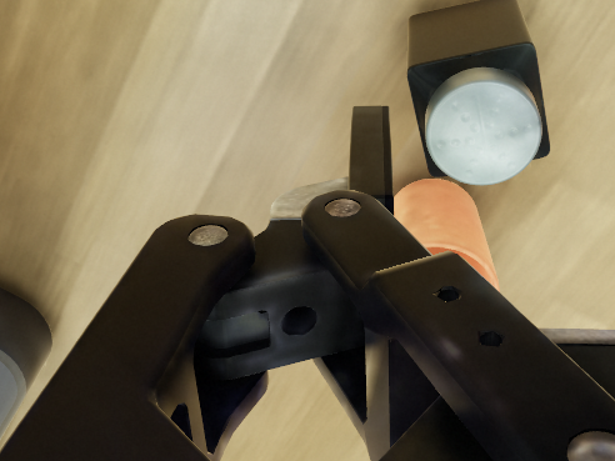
how far do the fingers have to go forward to get to the black bottle seen at <483, 43>
Reply in plain English.
The fingertips would draw even with the black bottle seen at <483, 43> after a forward move of 7.3 centimetres.
How far must the fingertips go to be at the spot at pixel <585, 295>? Reply in plain English.
From the end effector fingertips to the spot at pixel <585, 295> it is 17.1 centimetres.
Work out how far the spot at pixel <48, 151> is from the camera's viewpoint. Reply in plain English.
The spot at pixel <48, 151> sits 30.8 centimetres from the camera.
Figure out the distance from the fingertips to the spot at pixel <584, 5>. Reply in plain English.
Straight-line range from the fingertips to the spot at pixel <584, 5>: 12.0 centimetres.
Is the gripper to the left of the spot at pixel <48, 151> in the image?
No.
How far do I shift left or right to line up with the black bottle seen at <483, 43>? Reply in plain English.
To be in line with the black bottle seen at <483, 43>, the fingertips should slide 0.4 centimetres left.
